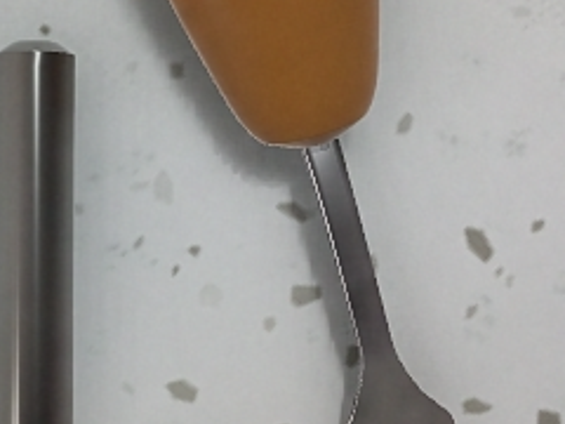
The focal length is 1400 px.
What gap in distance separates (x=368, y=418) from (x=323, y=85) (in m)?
0.045

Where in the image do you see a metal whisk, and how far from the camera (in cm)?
[20, 213], 16.8 cm

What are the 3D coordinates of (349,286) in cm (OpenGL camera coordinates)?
(0.8, -0.9, -17.6)

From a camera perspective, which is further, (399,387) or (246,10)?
(399,387)

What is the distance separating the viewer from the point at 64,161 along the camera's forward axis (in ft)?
0.560

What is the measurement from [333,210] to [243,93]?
0.063 feet

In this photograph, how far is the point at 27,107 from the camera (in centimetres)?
16.8

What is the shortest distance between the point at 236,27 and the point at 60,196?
30 mm

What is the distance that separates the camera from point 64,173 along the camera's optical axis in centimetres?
17.1

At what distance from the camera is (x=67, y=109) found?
17.1 centimetres

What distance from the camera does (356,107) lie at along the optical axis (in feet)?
0.553

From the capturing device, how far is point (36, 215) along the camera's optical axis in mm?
168

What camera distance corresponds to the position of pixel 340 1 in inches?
6.38

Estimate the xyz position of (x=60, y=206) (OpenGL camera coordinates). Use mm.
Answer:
(-27, 1, -170)

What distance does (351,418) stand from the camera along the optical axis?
0.597 ft

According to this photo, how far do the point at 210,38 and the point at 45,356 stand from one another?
4.3 centimetres
